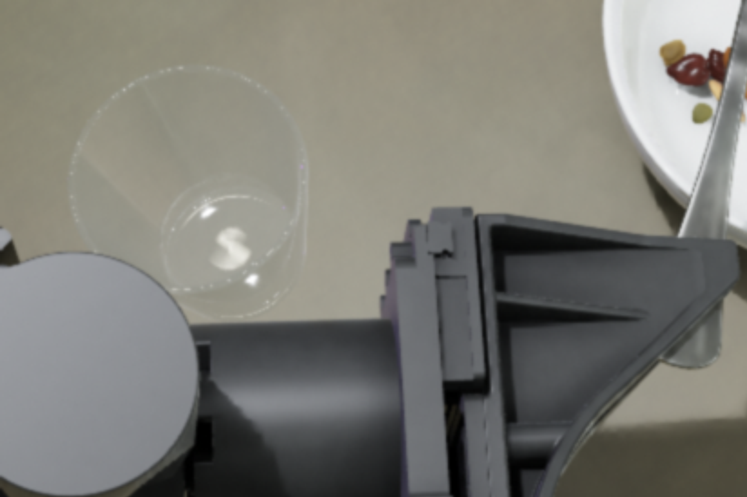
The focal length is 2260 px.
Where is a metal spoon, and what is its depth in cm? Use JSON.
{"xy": [709, 204], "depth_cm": 65.2}
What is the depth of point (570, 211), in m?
0.790
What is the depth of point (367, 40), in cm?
81.1
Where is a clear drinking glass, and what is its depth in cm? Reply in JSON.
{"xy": [214, 194], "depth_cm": 77.8}
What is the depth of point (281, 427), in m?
0.584
